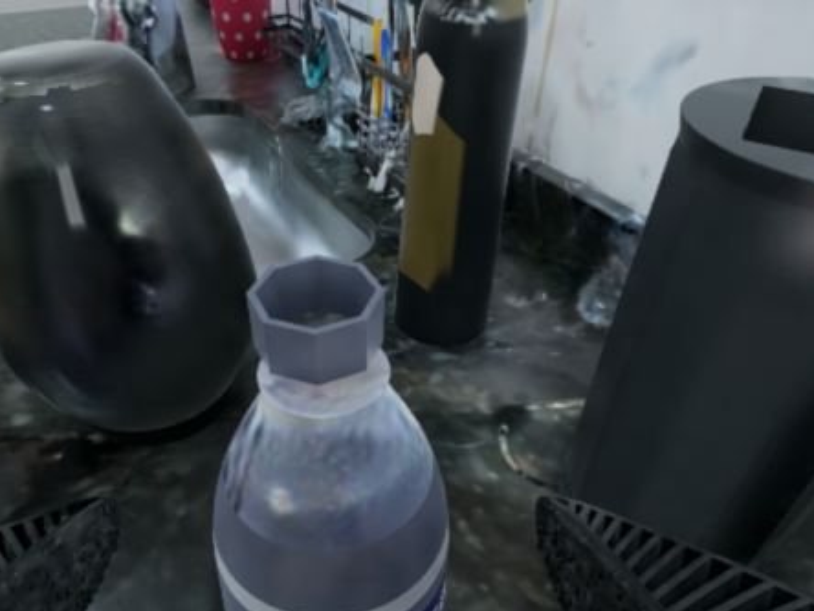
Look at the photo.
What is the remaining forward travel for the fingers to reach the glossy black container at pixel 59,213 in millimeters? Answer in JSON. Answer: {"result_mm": 132}
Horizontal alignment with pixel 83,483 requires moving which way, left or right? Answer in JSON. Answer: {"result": "left"}
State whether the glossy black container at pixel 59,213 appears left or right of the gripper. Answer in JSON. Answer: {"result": "left"}
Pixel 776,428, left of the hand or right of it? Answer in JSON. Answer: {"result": "right"}
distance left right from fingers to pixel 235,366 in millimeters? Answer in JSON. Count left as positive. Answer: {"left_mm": 64}
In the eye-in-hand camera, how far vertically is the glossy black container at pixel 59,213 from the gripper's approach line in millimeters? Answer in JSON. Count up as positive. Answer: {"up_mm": 41}
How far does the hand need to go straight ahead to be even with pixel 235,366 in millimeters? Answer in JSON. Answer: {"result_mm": 193}
